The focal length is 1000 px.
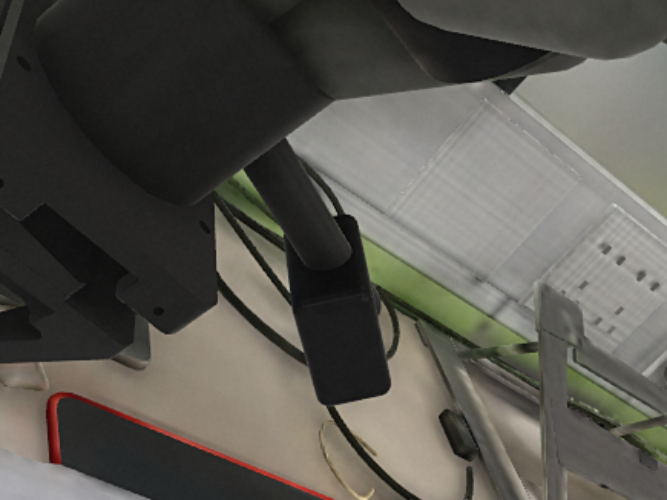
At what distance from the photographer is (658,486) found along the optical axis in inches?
22.42

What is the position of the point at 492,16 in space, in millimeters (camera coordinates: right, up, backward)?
(26, 38, -166)

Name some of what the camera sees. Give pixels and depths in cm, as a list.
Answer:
- black desk mat (235, 499): 34.5 cm

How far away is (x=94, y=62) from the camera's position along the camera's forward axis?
8.82 inches

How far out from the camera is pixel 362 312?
0.274 meters

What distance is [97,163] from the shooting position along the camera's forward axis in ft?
0.737

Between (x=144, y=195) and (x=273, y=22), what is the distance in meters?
0.049

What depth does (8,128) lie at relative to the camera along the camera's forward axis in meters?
0.202

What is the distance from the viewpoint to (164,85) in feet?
0.727

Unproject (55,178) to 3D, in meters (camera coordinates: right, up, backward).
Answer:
(-0.056, 0.014, -0.205)

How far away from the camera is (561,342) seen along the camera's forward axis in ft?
1.875

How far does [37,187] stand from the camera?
20.6cm
